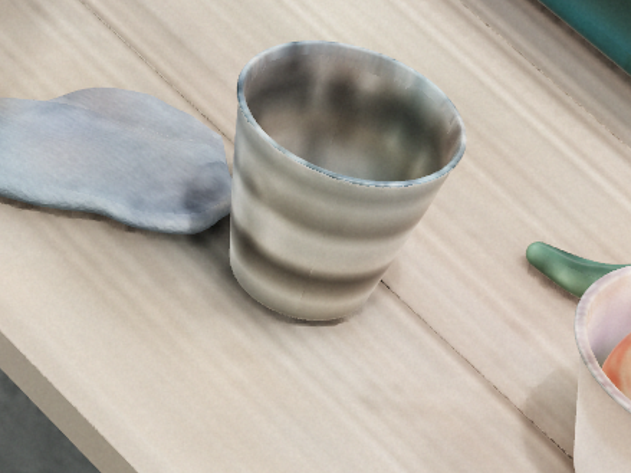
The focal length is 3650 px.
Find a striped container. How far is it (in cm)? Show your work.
Position in the image: (329, 161)
Endpoints: (340, 317), (355, 46)
Apparent span = √((355 − 340)² + (317 − 46)²) = 271 px
Real span ≈ 9.3 cm
Depth = focal length × real span ÷ apparent span = 3650 × 9.3 ÷ 271 = 125.3 cm
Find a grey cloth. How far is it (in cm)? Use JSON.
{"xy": [3, 147], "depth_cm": 125.8}
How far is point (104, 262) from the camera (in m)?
1.242
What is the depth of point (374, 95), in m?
1.253
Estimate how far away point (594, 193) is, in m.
1.350
